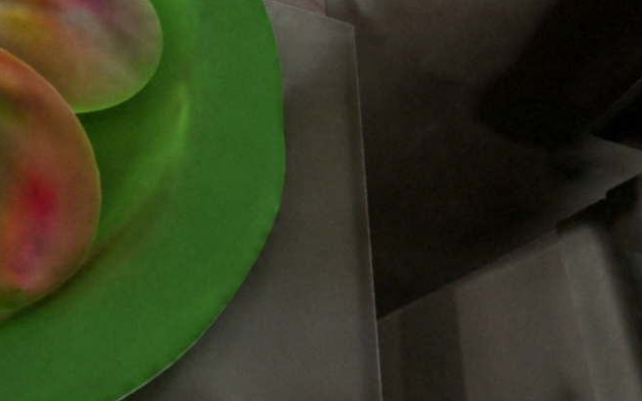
From the camera's point of view, is the point at x=380, y=294 or the point at x=234, y=46 farther away?
A: the point at x=234, y=46
B: the point at x=380, y=294
B

Let me check the distance from the point at x=470, y=379 to the point at x=380, y=294.
A: 51.3 cm
B: 79.9 cm
C: 32.9 cm
D: 21.1 cm
A

I need the actual distance from the point at x=234, y=46 to the point at x=575, y=361, not the on-screen one.
A: 8.9 cm
B: 15.2 cm
B

So how far away from us is the point at x=262, y=149 in this picture?
A: 6.1 cm
B: 3.2 cm
C: 11.5 cm
C

Which is nearest the camera out of the point at x=337, y=106 and the point at x=497, y=193?
A: the point at x=337, y=106
B: the point at x=497, y=193
A

distance camera the point at x=470, y=379
A: 9.8 cm
B: 20.4 cm
B

